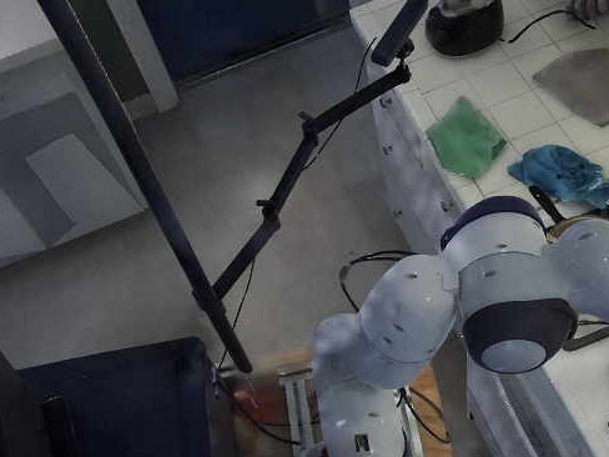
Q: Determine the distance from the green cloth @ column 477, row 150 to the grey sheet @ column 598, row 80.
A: 0.32m.
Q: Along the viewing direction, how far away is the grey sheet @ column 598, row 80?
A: 1.84m.
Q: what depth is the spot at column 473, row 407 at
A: 2.18m.
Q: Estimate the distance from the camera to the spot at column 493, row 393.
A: 1.89m.
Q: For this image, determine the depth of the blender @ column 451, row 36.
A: 1.94m.
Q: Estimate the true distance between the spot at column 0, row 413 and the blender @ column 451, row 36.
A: 1.31m.
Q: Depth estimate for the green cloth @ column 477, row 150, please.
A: 1.79m.
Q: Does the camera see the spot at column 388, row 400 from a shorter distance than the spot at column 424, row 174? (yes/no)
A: Yes.
